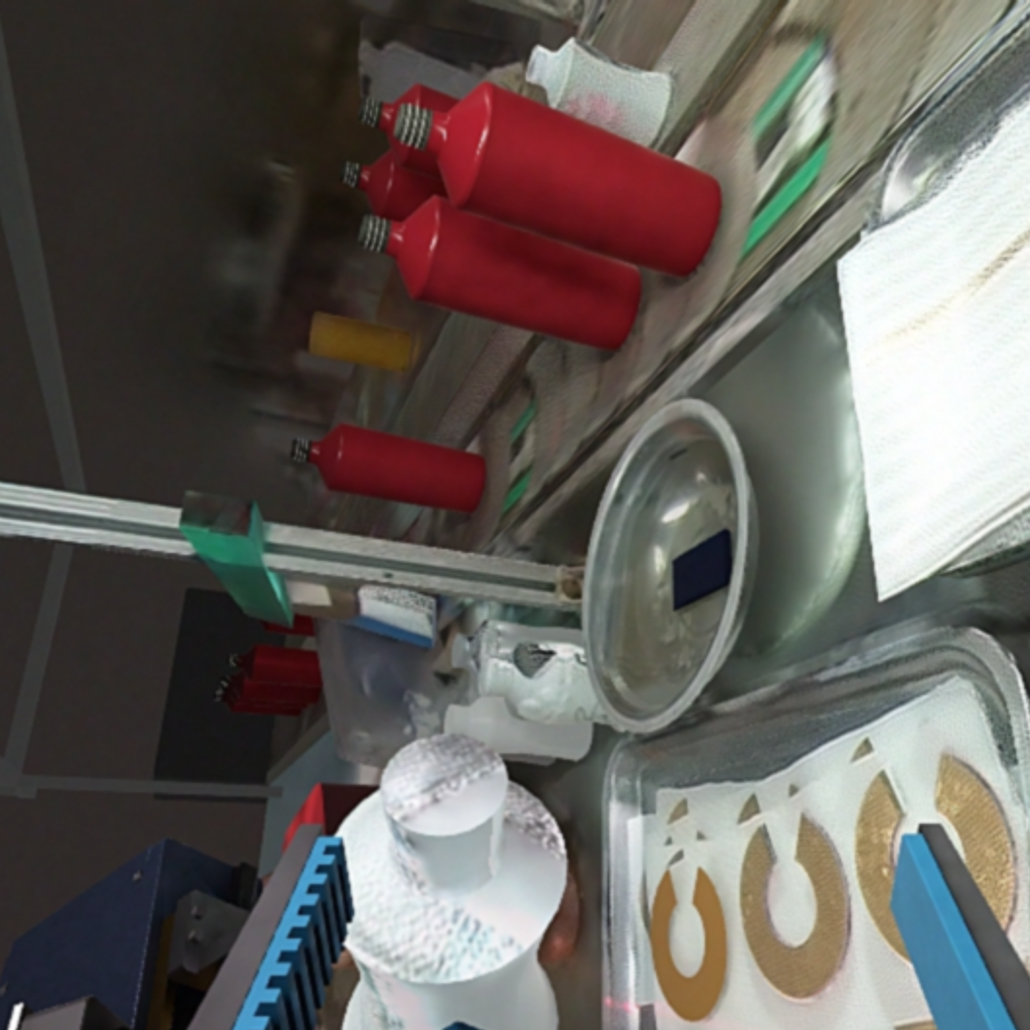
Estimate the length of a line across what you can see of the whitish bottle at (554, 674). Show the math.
Actual size ≈ 5.6 cm
Edges: (549, 724), (558, 642)
Size in pixels = √((558 − 549)² + (724 − 642)²) = 82 px
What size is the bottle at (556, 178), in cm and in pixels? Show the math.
Actual size ≈ 21.5 cm
Edges: (397, 115), (712, 241)
Size in pixels = √((712 − 397)² + (241 − 115)²) = 339 px
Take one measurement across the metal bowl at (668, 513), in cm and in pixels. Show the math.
Actual size ≈ 20.1 cm
Edges: (638, 731), (704, 401)
Size in pixels = √((704 − 638)² + (731 − 401)²) = 337 px
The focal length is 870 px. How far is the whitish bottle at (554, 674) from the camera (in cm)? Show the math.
Distance from the camera = focal length × actual size ÷ size in pixels = 870 × 5.6 ÷ 82 = 59.4 cm
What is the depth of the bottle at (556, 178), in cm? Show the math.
Distance from the camera = focal length × actual size ÷ size in pixels = 870 × 21.5 ÷ 339 = 55.2 cm
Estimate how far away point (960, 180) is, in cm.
35.2
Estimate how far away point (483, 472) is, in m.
1.024
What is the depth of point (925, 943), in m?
0.127
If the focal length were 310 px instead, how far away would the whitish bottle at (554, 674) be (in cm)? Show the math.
Distance from the camera = focal length × actual size ÷ size in pixels = 310 × 5.6 ÷ 82 = 21.2 cm
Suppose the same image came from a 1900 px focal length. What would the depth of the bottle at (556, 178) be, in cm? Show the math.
Distance from the camera = focal length × actual size ÷ size in pixels = 1900 × 21.5 ÷ 339 = 120.5 cm
